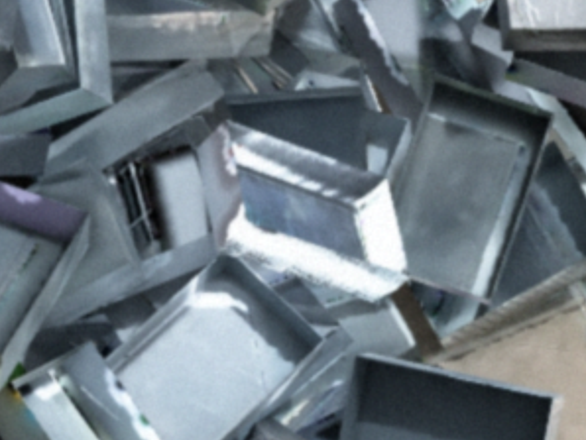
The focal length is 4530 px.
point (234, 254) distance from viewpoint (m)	4.4
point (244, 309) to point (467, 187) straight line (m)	0.3
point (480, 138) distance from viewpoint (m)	4.6
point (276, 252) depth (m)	4.4
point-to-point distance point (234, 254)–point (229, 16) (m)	0.2
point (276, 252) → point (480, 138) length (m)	0.3
